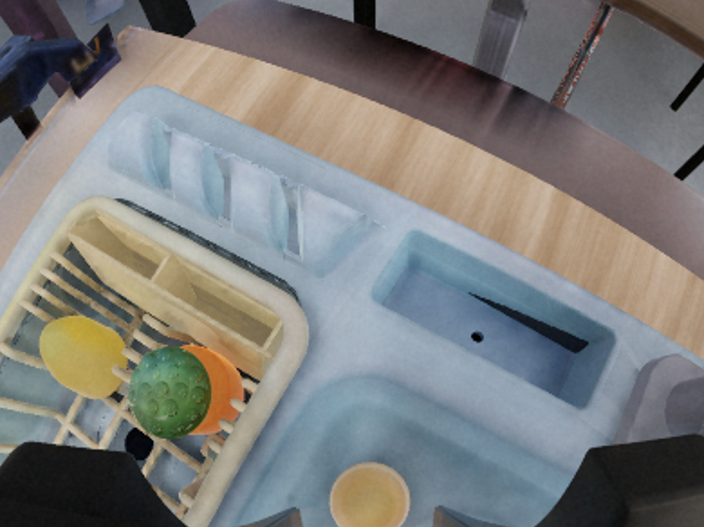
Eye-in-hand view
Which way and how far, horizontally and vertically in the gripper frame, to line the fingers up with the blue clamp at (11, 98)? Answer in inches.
Move the gripper 10.3 in left and 6.5 in up.
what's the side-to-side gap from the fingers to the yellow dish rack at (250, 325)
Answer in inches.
About 2.1 in left, I think.
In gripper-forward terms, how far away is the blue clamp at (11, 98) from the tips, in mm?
189 mm from the fingertips.
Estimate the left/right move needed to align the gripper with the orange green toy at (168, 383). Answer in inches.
2.7 in left or so.
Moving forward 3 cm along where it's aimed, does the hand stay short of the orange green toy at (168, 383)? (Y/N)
N.
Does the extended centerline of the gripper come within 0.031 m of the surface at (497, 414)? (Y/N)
N.
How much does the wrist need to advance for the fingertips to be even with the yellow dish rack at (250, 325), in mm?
The yellow dish rack at (250, 325): 77 mm.
